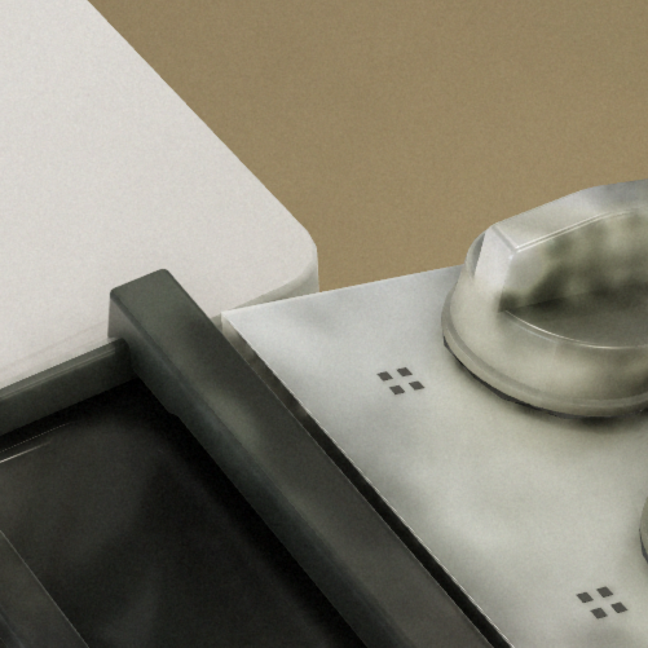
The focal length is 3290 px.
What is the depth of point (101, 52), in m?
0.794
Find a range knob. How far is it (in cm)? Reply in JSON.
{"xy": [590, 298], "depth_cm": 70.9}
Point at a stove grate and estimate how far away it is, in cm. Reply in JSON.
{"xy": [141, 322], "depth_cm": 68.0}
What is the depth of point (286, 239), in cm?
74.3
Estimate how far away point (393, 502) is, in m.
0.666
